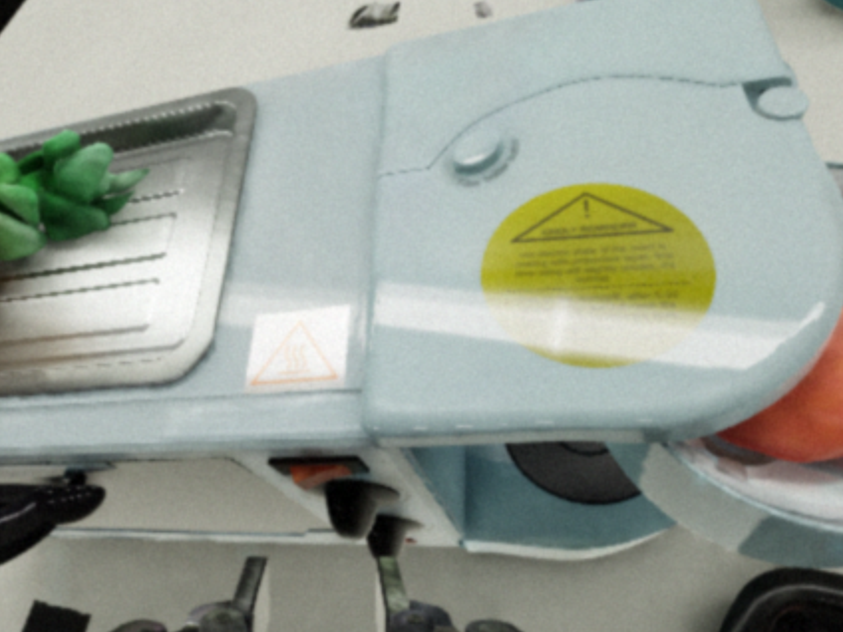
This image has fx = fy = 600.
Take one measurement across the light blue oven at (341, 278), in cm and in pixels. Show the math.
Actual size: about 20.2 cm
Edge pixels: (340, 63), (344, 544)
Size in pixels = sqrt((344 - 340)^2 + (544 - 63)^2) = 481 px
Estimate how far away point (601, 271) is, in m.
0.179
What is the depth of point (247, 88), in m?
0.286
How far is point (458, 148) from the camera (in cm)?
21.3
